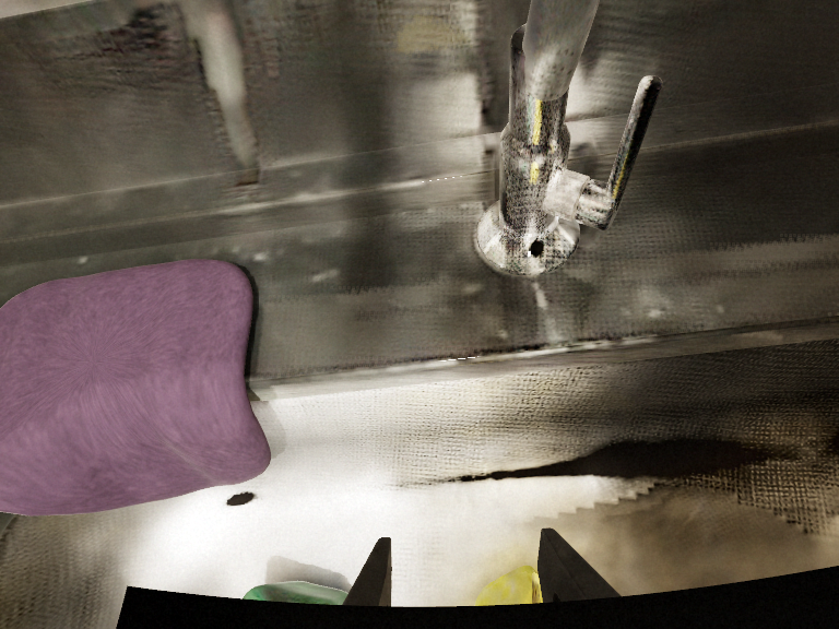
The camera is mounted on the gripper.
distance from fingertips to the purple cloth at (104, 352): 0.197 m
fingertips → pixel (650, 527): 0.207 m
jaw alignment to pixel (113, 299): left 0.166 m, up 0.022 m
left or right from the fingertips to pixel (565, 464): right
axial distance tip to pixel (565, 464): 0.150 m
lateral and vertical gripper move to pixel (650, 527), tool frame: right 0.121 m, down 0.114 m
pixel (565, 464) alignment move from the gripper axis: right 0.077 m, down 0.090 m
